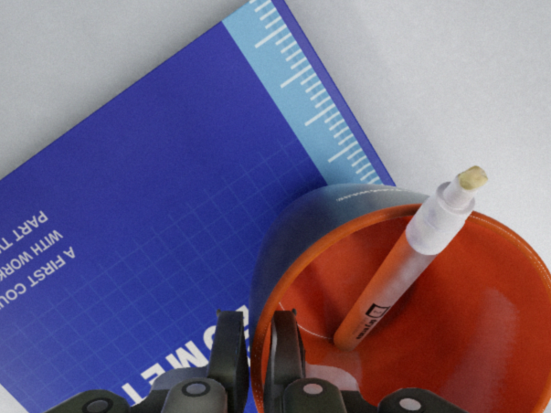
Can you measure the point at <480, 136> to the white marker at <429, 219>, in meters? 0.178 m
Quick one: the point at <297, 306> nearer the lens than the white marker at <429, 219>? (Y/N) N
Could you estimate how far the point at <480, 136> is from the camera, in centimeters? 27.0 cm
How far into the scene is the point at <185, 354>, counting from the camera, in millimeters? 243 mm
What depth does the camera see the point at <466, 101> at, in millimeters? 265 mm
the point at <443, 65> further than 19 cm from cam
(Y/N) Y
